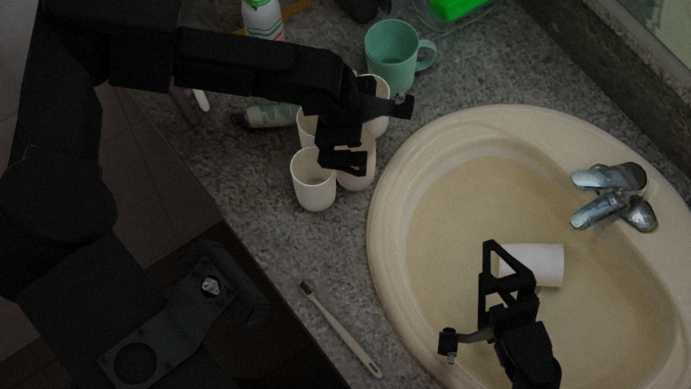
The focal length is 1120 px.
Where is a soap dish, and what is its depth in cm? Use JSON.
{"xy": [420, 8], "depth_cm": 181.0}
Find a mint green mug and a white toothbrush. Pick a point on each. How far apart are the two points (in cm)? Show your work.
Mint green mug: pixel (395, 48), depth ≈ 174.5 cm
White toothbrush: pixel (339, 331), depth ≈ 156.6 cm
Difference across the image ≈ 42.8 cm
Depth difference = 174.5 − 156.6 = 17.9 cm
Distance = √(difference across the image² + depth difference²) = √(42.8² + 17.9²) = 46.4 cm
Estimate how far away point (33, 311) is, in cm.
104.5
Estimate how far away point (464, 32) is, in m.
1.791
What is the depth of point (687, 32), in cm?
148.1
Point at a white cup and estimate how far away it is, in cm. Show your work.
Pixel: (310, 183)
Edges: (293, 184), (335, 173)
Apparent span = √((335 − 293)² + (184 − 173)²) = 43 px
Physical span ≈ 6.5 cm
Distance = focal length × physical span / apparent span = 1120 × 6.5 / 43 = 169.3 cm
